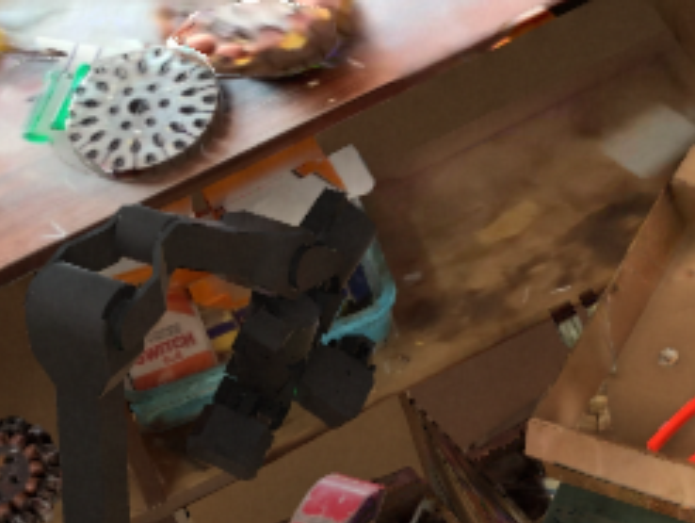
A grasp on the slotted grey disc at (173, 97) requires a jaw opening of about 0.12 meters.
